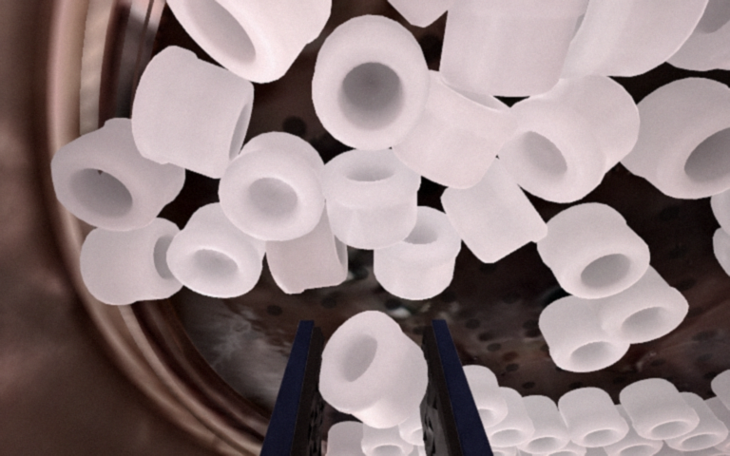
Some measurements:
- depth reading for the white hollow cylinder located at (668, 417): 143 mm
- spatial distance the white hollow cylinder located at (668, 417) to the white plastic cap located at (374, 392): 147 mm
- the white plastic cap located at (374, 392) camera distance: 73 mm
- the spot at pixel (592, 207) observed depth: 97 mm
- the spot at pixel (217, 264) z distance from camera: 97 mm
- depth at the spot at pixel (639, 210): 102 mm
